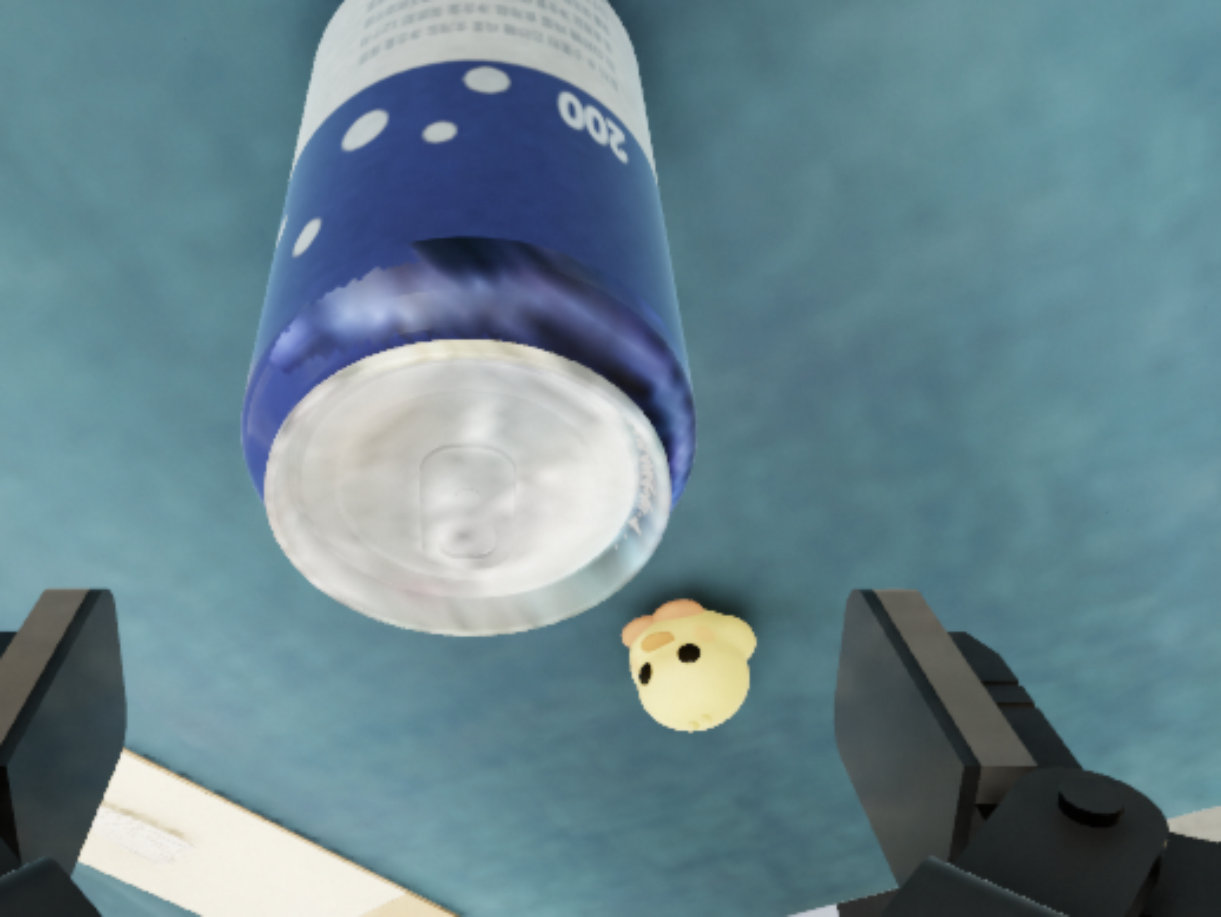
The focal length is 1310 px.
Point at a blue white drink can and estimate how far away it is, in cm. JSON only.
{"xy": [397, 326], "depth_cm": 16.2}
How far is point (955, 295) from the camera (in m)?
0.298
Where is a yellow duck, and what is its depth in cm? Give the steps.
Pixel: (705, 658)
Endpoints: (672, 601), (718, 723)
Size in pixels = √((718 − 672)² + (723 − 601)²) = 130 px
Physical size ≈ 3.5 cm
Distance = focal length × physical size ÷ size in pixels = 1310 × 3.5 ÷ 130 = 35.3 cm
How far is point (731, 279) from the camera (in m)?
0.295
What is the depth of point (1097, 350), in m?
0.308
